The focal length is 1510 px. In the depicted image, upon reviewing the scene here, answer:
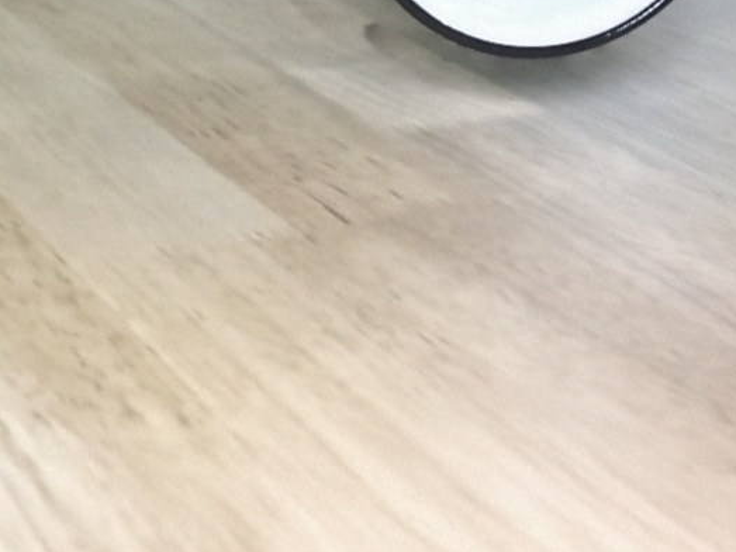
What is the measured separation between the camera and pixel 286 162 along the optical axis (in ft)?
1.162

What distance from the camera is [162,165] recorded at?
0.346 m

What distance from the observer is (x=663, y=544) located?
229 mm

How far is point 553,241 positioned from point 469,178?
0.037 metres

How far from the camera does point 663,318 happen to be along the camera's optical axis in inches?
11.70

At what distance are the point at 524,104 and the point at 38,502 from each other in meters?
0.219

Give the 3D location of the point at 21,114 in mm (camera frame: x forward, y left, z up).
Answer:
(367, 85, 39)

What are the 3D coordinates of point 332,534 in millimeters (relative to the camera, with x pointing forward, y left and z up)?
(223, 5, -38)

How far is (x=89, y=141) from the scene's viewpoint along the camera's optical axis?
355mm

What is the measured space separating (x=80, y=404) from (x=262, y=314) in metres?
0.046

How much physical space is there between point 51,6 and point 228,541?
272mm

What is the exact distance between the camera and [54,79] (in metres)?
0.392

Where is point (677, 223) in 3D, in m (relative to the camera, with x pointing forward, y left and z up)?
(0.342, -0.070, 0.012)

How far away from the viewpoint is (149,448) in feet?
0.785

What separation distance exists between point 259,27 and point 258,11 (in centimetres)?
1.6

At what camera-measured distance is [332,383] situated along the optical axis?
0.863ft

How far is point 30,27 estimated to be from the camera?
0.431 meters

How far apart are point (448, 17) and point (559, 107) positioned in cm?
5.7

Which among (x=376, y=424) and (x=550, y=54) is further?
(x=550, y=54)
